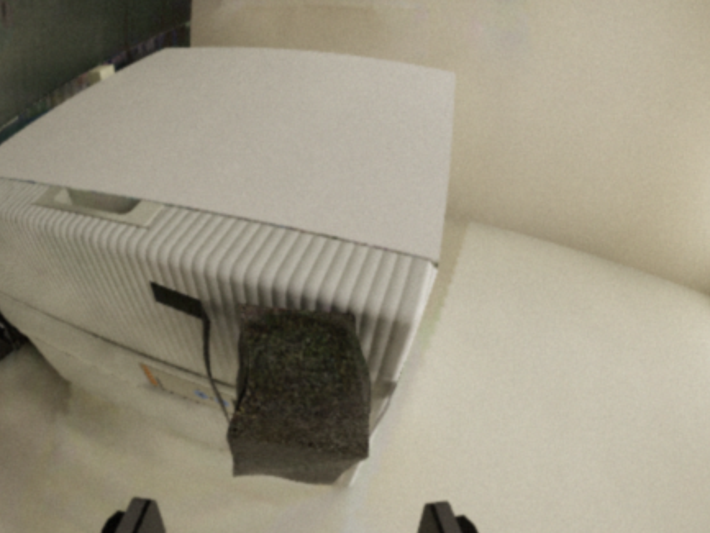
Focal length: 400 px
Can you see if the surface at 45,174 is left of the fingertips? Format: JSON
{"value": true}
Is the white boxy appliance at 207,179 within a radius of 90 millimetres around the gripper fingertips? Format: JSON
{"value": false}
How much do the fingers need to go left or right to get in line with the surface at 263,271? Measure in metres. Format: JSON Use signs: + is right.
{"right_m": -0.016}
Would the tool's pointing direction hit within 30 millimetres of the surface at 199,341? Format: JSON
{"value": false}
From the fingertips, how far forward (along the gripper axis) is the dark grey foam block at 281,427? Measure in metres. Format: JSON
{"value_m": 0.043}
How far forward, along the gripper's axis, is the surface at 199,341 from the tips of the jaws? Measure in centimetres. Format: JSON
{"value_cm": 15.0}
